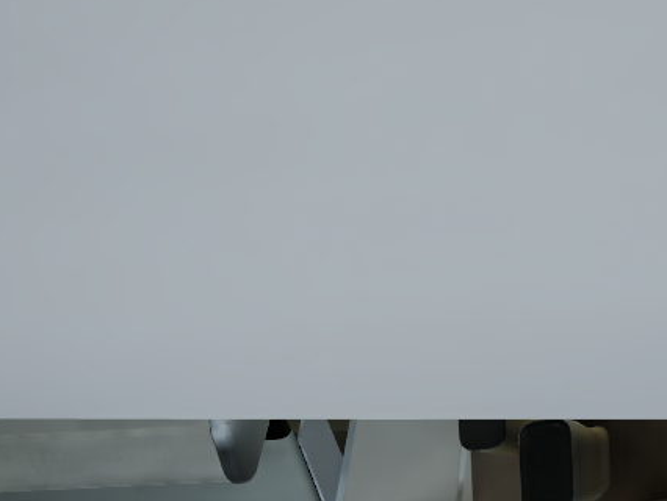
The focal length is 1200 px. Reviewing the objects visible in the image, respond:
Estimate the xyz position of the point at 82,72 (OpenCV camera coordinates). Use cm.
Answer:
(-3.1, -2.2, 16.1)

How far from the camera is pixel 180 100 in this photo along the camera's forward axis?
16.1 centimetres

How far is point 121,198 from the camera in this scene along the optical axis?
6.83 inches

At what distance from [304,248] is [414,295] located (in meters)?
0.017

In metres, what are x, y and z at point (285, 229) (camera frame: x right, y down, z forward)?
(-0.006, -0.003, 0.172)

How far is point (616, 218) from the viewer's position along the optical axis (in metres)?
0.161

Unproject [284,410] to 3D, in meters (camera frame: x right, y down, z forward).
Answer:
(-0.008, 0.026, 0.198)

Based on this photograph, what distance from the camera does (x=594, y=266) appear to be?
0.167 metres

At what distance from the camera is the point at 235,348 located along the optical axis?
0.624 feet

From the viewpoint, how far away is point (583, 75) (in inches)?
5.82

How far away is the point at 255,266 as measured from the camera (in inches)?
7.01

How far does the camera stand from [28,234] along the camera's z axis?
7.13 inches

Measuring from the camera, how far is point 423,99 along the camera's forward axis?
154 millimetres

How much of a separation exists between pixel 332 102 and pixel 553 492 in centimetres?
16.3
